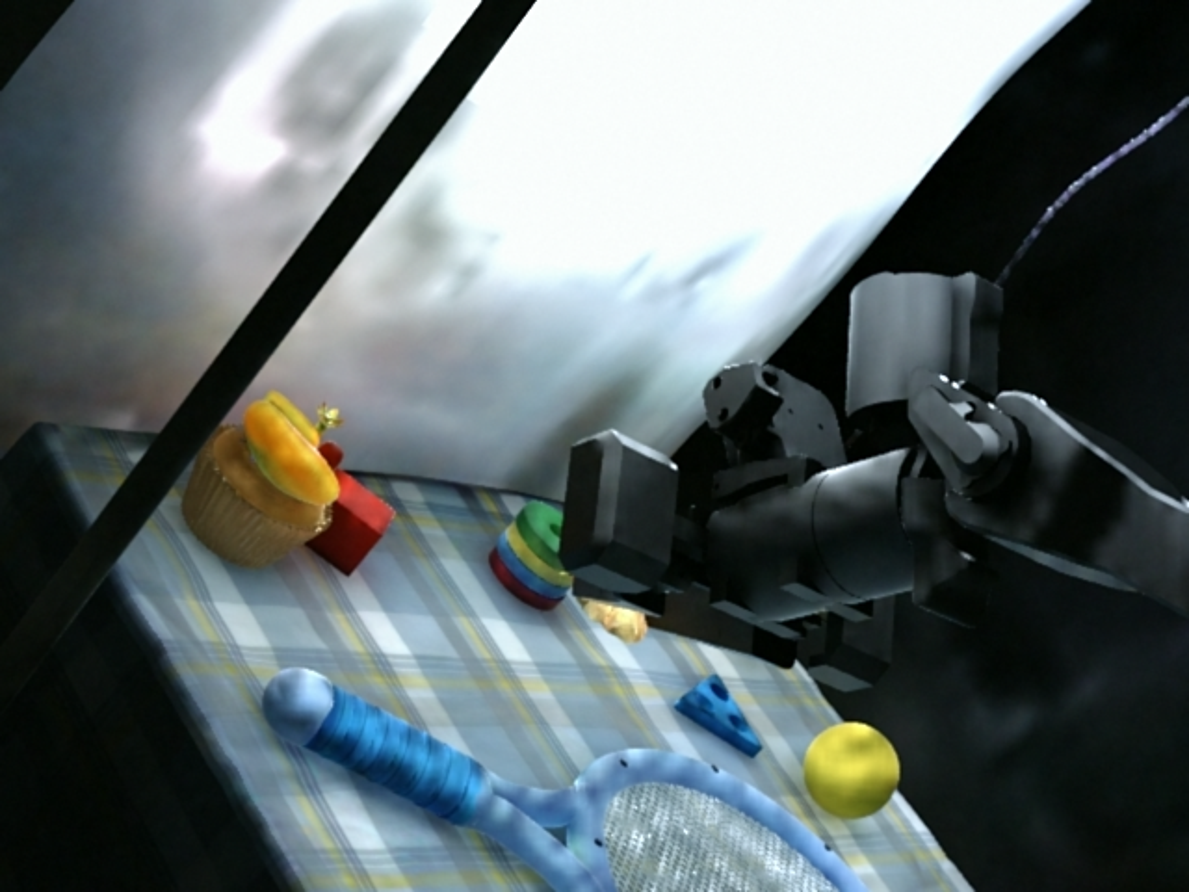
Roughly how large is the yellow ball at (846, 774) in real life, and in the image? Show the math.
True size: about 4.9 cm
Edges: (817, 804), (884, 737)
Size in the image = sqrt((884 - 817)^2 + (804 - 737)^2) = 95 px
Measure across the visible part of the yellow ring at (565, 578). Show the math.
True size: about 4.1 cm
Edges: (507, 531), (566, 587)
Size in the image = sqrt((566 - 507)^2 + (587 - 531)^2) = 81 px
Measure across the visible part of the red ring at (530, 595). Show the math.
True size: about 4.2 cm
Edges: (488, 560), (556, 607)
Size in the image = sqrt((556 - 488)^2 + (607 - 560)^2) = 83 px
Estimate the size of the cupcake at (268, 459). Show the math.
True size: about 7.8 cm
Edges: (243, 568), (283, 396)
Size in the image = sqrt((283 - 243)^2 + (568 - 396)^2) = 177 px
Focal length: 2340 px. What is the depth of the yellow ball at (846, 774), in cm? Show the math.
Distance from the camera = focal length * true size / size in the image = 2340 * 4.9 / 95 = 120.7 cm
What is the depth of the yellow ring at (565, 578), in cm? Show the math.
Distance from the camera = focal length * true size / size in the image = 2340 * 4.1 / 81 = 118.4 cm
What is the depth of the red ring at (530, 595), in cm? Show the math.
Distance from the camera = focal length * true size / size in the image = 2340 * 4.2 / 83 = 118.4 cm
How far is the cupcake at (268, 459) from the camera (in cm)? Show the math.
Distance from the camera = focal length * true size / size in the image = 2340 * 7.8 / 177 = 103.1 cm
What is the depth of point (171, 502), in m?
1.034
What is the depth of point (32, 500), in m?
1.005
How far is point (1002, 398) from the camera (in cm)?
90.9
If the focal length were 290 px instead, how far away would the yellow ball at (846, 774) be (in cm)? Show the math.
Distance from the camera = focal length * true size / size in the image = 290 * 4.9 / 95 = 15.0 cm
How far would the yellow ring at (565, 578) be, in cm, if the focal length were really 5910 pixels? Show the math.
Distance from the camera = focal length * true size / size in the image = 5910 * 4.1 / 81 = 299.1 cm
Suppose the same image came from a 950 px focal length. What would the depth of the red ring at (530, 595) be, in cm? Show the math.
Distance from the camera = focal length * true size / size in the image = 950 * 4.2 / 83 = 48.1 cm
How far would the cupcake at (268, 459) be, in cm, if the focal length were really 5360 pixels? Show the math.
Distance from the camera = focal length * true size / size in the image = 5360 * 7.8 / 177 = 236.2 cm
